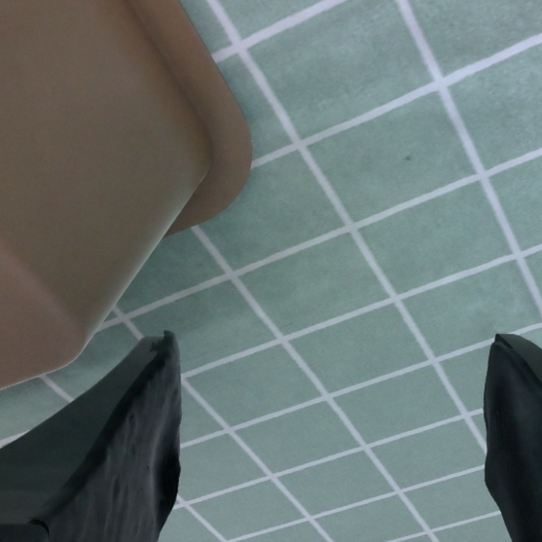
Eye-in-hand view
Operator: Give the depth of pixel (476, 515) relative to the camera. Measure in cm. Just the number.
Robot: 41.2
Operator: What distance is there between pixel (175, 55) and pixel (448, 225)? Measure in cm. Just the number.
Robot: 11.1
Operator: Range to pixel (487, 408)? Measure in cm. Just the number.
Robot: 14.3
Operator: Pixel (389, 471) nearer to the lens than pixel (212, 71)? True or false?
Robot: False
